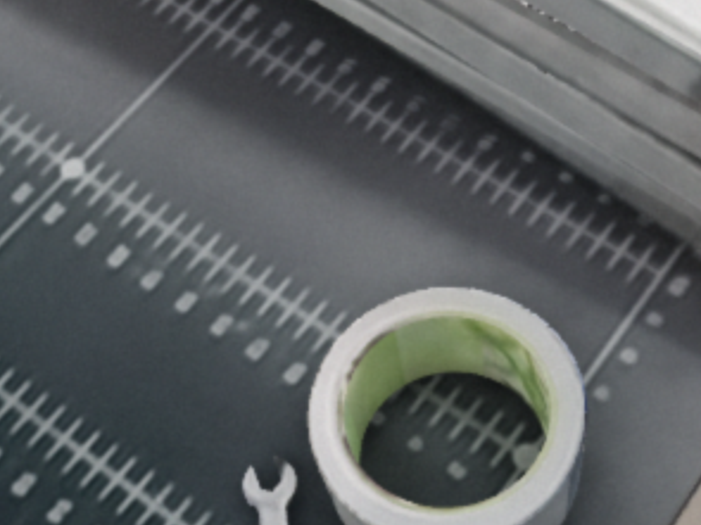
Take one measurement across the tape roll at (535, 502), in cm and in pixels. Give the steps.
Real size ≈ 9.7 cm
Opposite edges: (308, 434), (583, 434)
Size in the image = 583 - 308 = 275 px
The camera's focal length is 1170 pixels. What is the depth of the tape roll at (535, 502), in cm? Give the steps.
Depth = focal length · real size / size in the image = 1170 · 9.7 / 275 = 41.3 cm
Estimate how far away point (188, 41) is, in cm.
56.5
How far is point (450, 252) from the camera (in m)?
0.501
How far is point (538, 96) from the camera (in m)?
0.470
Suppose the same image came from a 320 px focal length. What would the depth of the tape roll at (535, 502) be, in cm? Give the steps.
Depth = focal length · real size / size in the image = 320 · 9.7 / 275 = 11.3 cm
